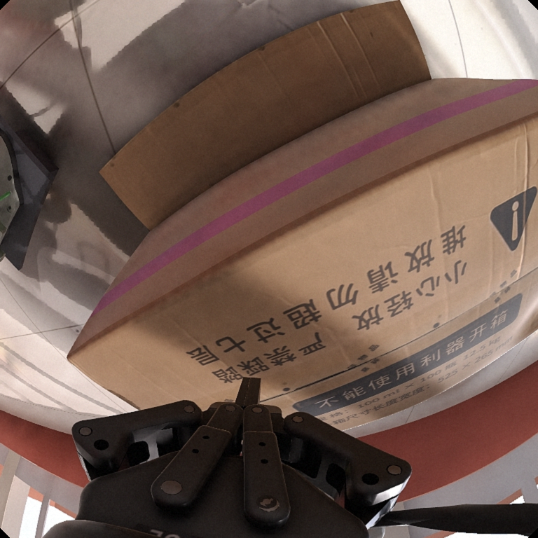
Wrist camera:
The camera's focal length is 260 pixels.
gripper aim correction toward the point at 223,21 (mm; count right and down as positive): [-55, -416]
TCP lateral offset to the point at 410,119 (mm; count right as positive): 125
gripper translation to the point at 162,257 (mm; positive means right and down and forward): [-87, -86, 66]
fingertips to the point at 223,21 along approach axis (mm): 85
TCP to the point at 410,119 along tool axis (mm): 19
